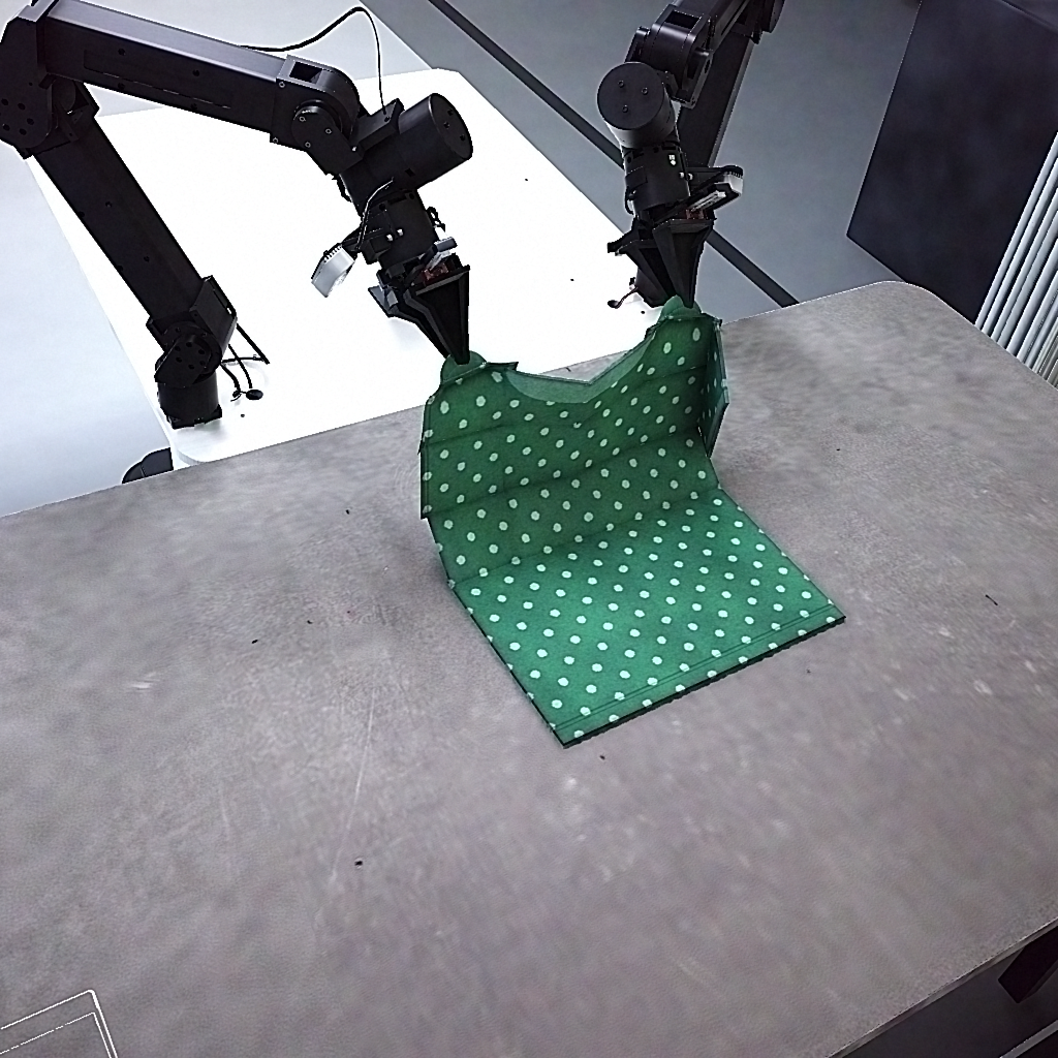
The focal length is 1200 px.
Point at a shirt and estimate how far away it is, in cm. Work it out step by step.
Position in the image: (597, 566)
Endpoints: (553, 376), (684, 691)
Span in pixels = sqrt((684 - 553)**2 + (691 - 376)**2) = 341 px
Physical span ~ 31.1 cm
Distance = focal length * physical span / span in pixels = 1200 * 31.1 / 341 = 109.4 cm
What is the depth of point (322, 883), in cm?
90.6
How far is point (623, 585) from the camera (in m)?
1.15
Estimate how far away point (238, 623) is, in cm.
107.8
